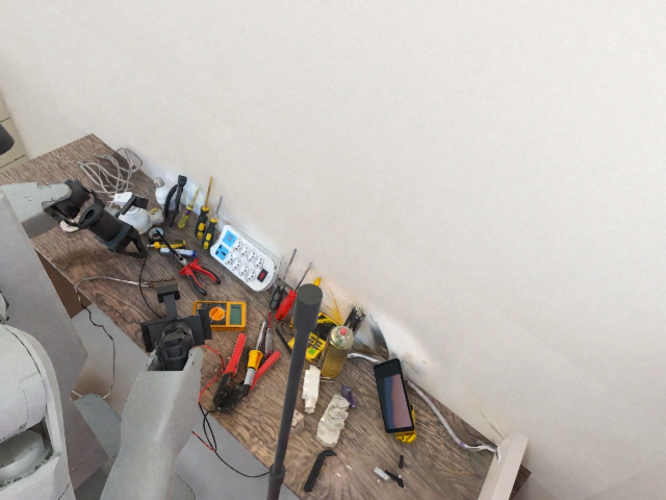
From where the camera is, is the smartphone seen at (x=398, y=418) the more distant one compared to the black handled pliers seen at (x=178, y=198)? Nope
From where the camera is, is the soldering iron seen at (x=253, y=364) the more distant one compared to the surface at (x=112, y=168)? Nope
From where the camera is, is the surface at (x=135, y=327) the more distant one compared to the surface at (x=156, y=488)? Yep
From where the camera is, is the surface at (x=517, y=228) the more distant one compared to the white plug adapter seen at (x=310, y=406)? Nope
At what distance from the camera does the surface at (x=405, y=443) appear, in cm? Approx. 120 centimeters
